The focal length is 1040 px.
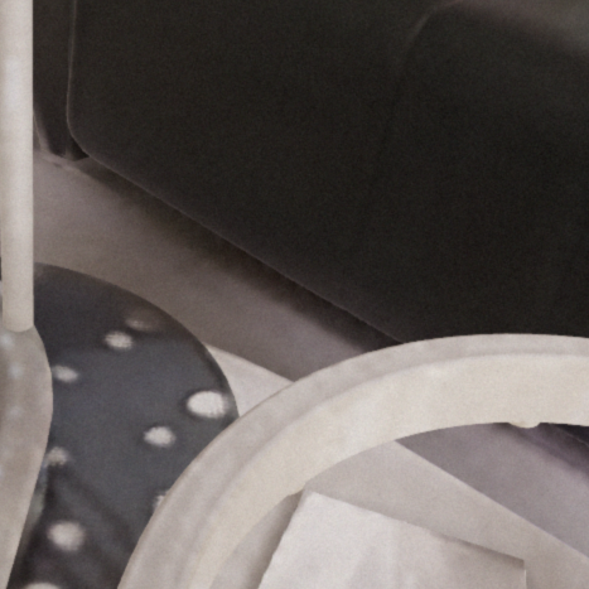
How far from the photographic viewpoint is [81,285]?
43.0cm

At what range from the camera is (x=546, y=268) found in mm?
914

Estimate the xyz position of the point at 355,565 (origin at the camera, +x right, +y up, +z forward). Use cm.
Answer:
(1.9, -8.5, 32.3)

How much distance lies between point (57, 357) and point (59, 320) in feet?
0.077

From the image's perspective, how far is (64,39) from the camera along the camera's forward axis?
1241 millimetres

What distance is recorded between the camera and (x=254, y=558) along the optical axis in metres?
0.324

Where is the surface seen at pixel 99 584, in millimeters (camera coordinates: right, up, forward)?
(-57, -85, 303)

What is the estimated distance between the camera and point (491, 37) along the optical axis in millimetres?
916

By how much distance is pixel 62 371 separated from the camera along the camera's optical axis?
1.253 feet

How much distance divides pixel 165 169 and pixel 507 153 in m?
0.425

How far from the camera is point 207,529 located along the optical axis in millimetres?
207

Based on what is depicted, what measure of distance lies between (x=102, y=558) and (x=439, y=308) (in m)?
0.712

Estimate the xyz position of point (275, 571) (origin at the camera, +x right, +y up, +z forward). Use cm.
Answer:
(-0.6, -8.5, 31.6)

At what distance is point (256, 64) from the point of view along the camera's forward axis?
3.446 ft

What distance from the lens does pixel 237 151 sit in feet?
3.611
